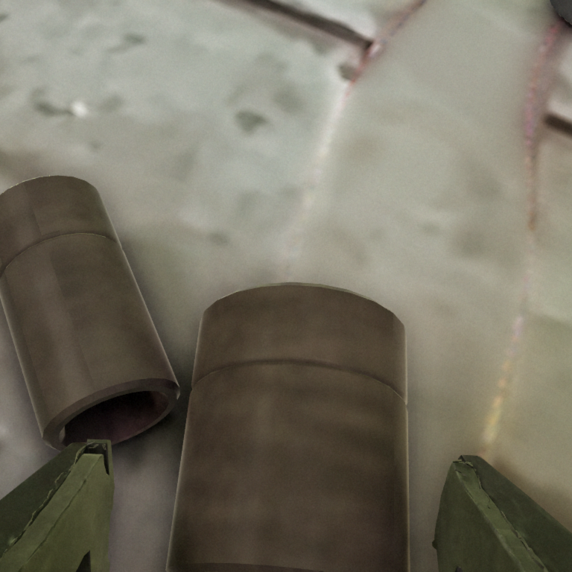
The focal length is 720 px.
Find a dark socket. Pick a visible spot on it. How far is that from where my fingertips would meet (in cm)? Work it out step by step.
Where the fingertips would meet: pixel (272, 486), depth ≈ 9.7 cm
Dark socket: pixel (80, 281), depth ≈ 11.2 cm
Forward = object depth - fingertip depth = 11.2 - 9.7 = 1.5 cm
Right of the fingertips ≈ -2.9 cm
Down from the fingertips ≈ -2.7 cm
Distance = √(forward² + right² + down²) = √(1.5² + (-2.9)² + (-2.7)²) = 4.2 cm
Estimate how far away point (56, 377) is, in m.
0.106
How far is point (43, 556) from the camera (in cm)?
6.9
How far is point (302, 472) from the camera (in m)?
0.086
